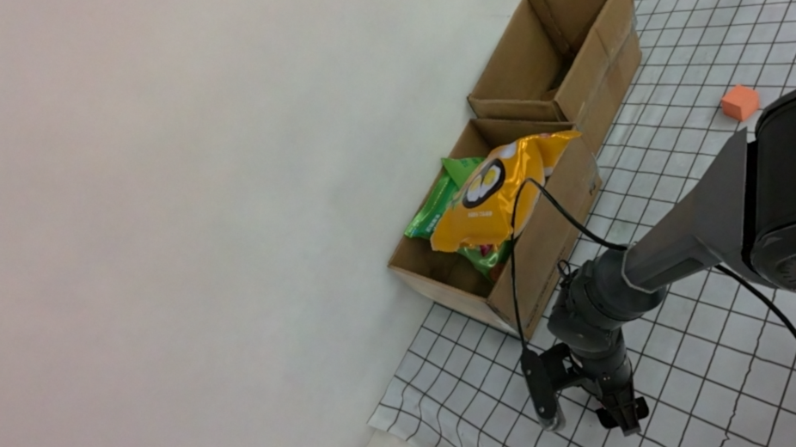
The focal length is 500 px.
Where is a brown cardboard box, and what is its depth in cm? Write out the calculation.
Location: (581, 41)
Endpoints: (508, 22), (631, 81)
Size in pixels = sqrt((631 - 508)**2 + (81 - 22)**2) = 136 px
Actual size ~ 25.0 cm
Distance = focal length * actual size / size in pixels = 500 * 25.0 / 136 = 91.9 cm
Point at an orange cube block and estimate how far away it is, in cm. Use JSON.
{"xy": [743, 107], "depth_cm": 74.9}
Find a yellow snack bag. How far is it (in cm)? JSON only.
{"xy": [493, 210], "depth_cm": 62.3}
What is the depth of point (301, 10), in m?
0.62
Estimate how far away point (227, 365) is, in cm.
62.8
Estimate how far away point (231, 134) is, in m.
0.58
